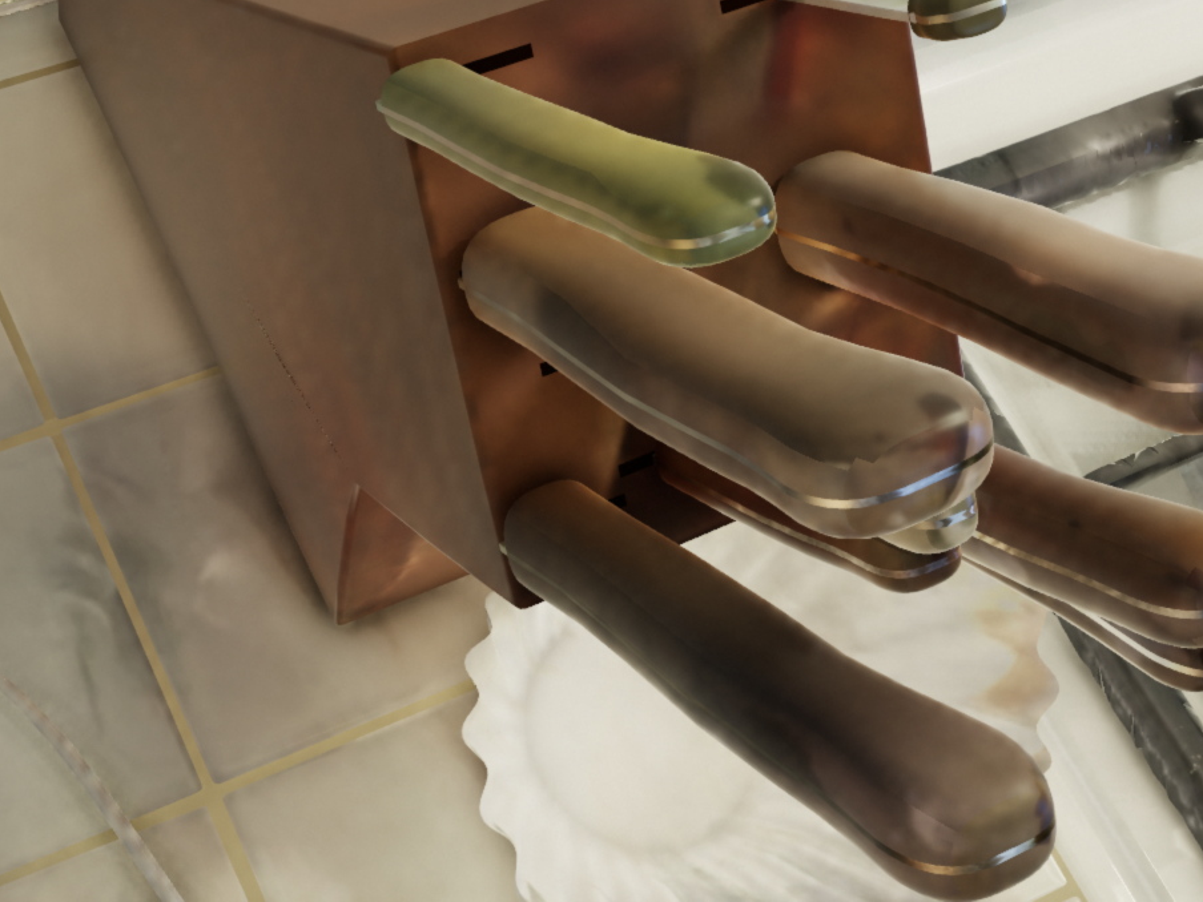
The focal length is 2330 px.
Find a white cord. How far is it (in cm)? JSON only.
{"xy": [152, 872], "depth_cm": 56.0}
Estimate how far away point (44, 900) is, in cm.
56.1
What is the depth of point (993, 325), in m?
0.391
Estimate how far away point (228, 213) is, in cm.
56.6
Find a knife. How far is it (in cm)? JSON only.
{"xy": [989, 821], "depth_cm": 32.4}
